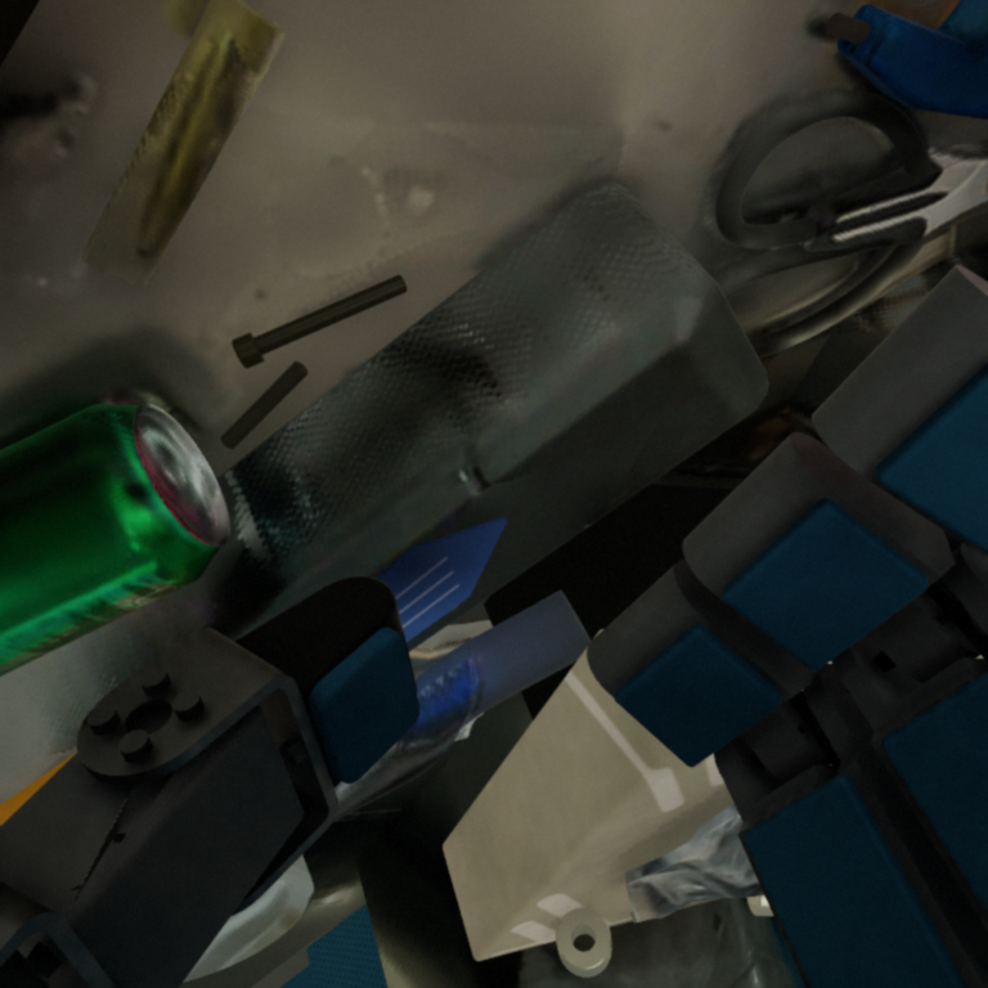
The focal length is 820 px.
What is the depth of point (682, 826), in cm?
24.7
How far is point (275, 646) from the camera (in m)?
0.129
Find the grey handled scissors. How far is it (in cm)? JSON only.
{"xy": [924, 188], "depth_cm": 30.6}
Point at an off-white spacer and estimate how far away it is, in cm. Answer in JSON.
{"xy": [578, 921], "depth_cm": 26.9}
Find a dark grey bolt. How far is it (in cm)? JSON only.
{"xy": [393, 287], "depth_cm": 26.5}
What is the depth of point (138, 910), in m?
0.102
